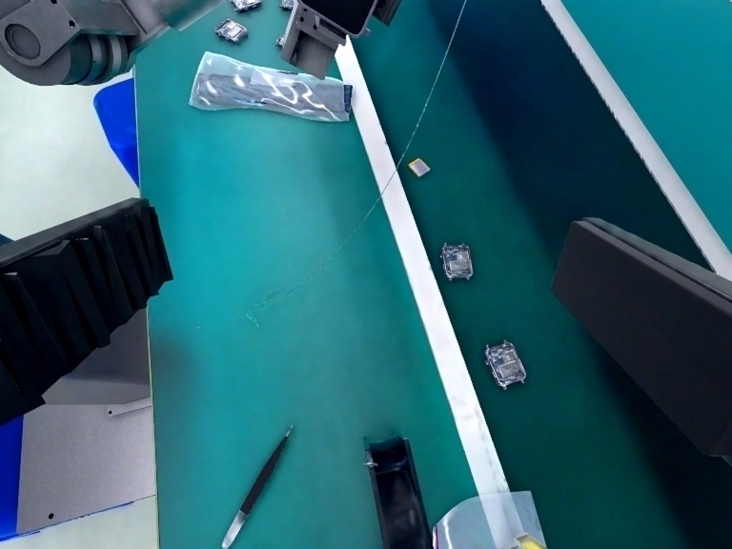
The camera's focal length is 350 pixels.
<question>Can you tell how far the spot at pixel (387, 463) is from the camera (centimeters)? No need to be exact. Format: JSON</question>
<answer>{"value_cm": 32}</answer>
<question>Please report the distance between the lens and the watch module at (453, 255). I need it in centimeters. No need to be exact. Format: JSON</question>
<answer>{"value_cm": 50}</answer>
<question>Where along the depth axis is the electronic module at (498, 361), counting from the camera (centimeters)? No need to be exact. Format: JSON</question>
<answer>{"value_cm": 45}</answer>
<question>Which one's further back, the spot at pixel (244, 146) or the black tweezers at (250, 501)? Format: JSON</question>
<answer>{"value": "spot at pixel (244, 146)"}</answer>
